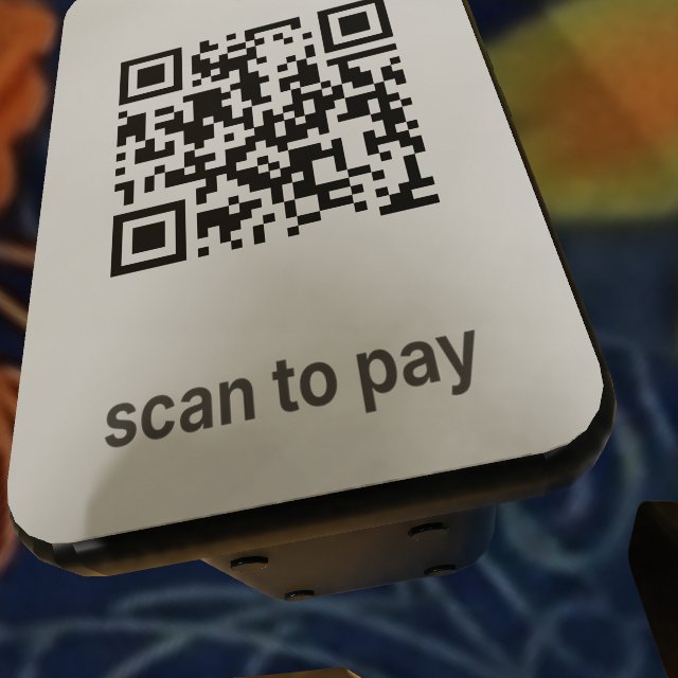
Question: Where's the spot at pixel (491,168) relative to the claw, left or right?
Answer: right

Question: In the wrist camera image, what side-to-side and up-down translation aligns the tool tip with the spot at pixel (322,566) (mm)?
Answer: 1 millimeter to the right, 39 millimeters down

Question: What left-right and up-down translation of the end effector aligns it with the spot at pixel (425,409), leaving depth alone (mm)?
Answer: 17 millimeters to the right, 9 millimeters up

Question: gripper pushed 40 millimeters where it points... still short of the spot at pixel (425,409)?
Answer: no

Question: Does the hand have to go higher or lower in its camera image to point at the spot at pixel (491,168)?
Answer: up

